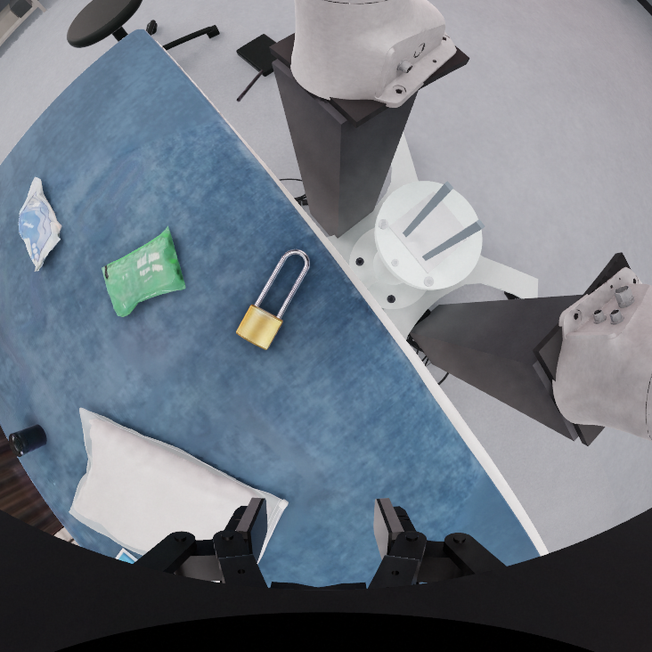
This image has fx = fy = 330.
> Work out how much farther the black square slab at (263, 65) lies from the camera than the green sachet at (140, 277) does. Use millimetres.
677
> Find the depth of the black cylinder at (37, 436). Use millimetres.
345
> camera-to-stool at (89, 26) minus camera-to-gold padlock at (251, 327)? Use millimetres.
270
